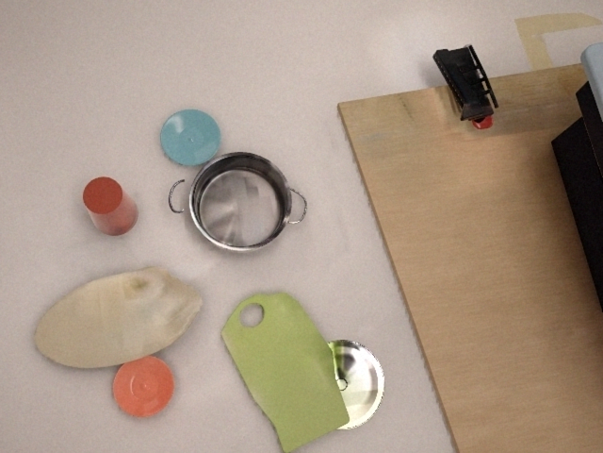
- The red tapered container near [116, 219] from the blue saucer near [189, 139], distance, in cm?
- About 12.0 centimetres.
- Work out how far the flat green slab near [311, 402] is from the camera's viewpoint. (in cm)
- It's roughly 62.7 centimetres from the lens.
- Now find how far the cream oval toy near [159, 301] is from the flat green slab near [311, 402]. (in cm)
- About 16.9 centimetres apart.
- I want to know how far the silver metal pot near [223, 211] is from the camera. (in cm)
- Somewhere near 66.8 centimetres.
